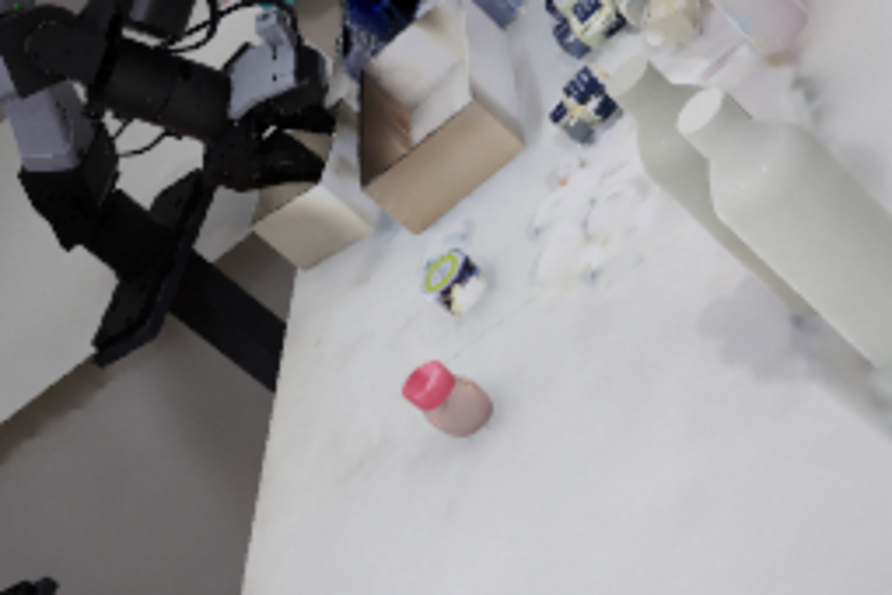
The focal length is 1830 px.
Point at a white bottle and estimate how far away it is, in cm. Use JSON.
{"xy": [806, 246], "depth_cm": 85.0}
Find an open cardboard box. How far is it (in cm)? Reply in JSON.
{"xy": [432, 92], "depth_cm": 151.6}
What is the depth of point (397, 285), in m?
1.338
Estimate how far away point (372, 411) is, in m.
1.239
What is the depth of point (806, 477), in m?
0.890
